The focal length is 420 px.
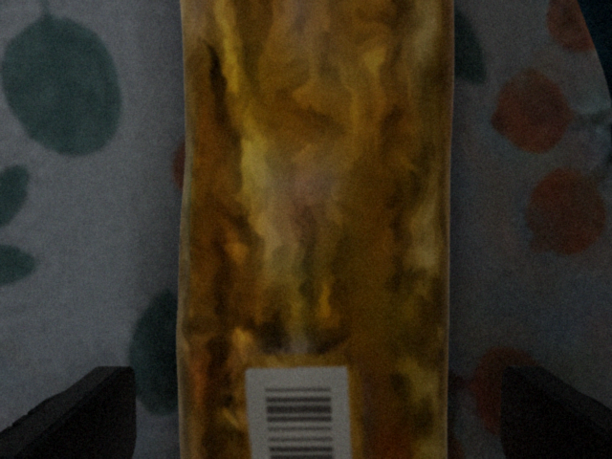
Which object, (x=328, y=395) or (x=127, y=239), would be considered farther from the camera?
(x=127, y=239)

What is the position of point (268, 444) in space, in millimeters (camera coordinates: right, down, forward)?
(-8, 46, 89)

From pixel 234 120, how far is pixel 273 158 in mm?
11

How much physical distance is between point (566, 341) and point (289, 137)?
9.5cm

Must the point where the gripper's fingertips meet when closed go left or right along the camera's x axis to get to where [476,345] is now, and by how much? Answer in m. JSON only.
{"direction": "right", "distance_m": 0.044}

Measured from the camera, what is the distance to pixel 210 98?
8.7 cm

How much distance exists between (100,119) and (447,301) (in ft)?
0.334

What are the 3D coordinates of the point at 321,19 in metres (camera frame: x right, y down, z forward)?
(0.003, -0.043, 0.085)

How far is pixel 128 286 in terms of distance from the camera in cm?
11.6

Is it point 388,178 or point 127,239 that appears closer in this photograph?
point 388,178

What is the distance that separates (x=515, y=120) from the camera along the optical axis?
11.3cm

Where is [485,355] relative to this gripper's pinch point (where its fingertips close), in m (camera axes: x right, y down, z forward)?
(0.047, -0.006, 0.014)

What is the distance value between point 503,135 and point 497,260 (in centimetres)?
3.4

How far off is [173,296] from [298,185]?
0.177 feet

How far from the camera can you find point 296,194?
0.086 metres

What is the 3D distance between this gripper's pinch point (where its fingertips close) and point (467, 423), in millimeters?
47

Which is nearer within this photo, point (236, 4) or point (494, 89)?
point (236, 4)

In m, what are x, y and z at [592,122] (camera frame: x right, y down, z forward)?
(0.077, -0.029, 0.113)

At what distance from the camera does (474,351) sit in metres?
0.116

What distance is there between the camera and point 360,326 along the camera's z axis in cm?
8.7

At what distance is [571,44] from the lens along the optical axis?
11.2cm

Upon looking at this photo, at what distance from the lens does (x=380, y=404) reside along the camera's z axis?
88mm

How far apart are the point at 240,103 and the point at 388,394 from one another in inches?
2.67

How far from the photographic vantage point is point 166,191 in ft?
0.376
